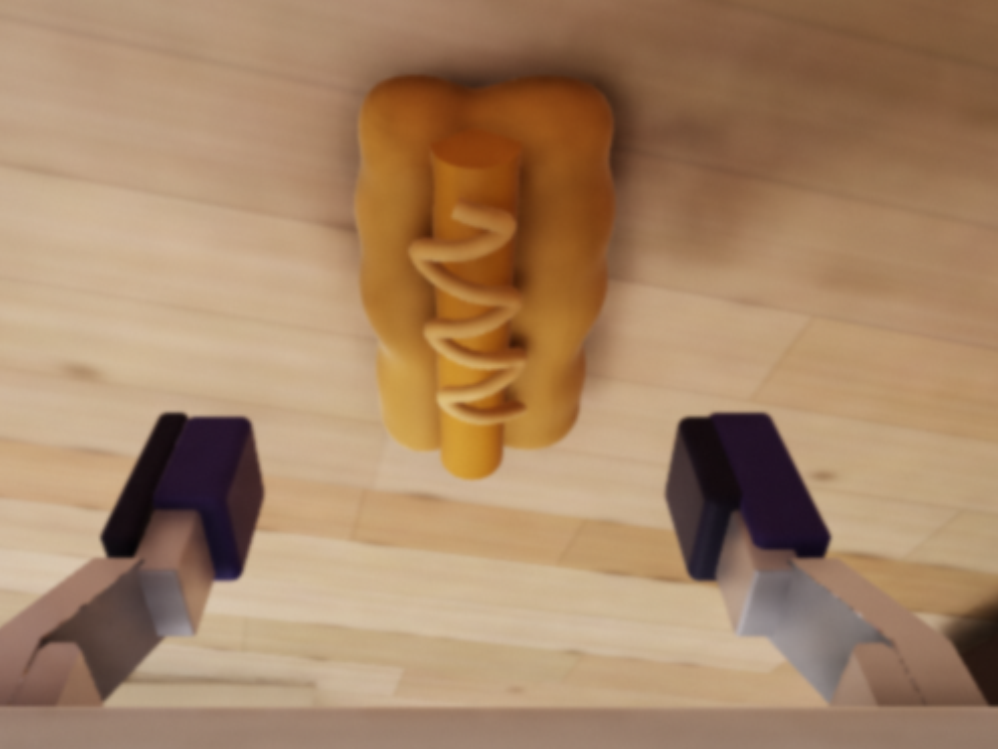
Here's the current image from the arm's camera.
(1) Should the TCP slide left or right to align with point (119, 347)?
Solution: Left, that's it.
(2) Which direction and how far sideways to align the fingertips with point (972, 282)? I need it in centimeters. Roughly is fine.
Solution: I'd say 12 cm to the right.
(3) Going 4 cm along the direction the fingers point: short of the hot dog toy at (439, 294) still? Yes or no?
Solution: No
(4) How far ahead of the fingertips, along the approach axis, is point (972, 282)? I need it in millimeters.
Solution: Point (972, 282) is 46 mm ahead.
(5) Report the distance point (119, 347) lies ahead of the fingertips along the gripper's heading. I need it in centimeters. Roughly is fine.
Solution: 5 cm along the approach axis.
